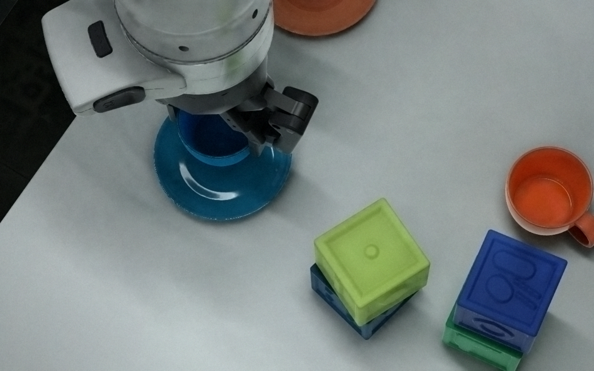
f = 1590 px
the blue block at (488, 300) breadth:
0.053 meters
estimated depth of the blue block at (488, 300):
0.988 meters
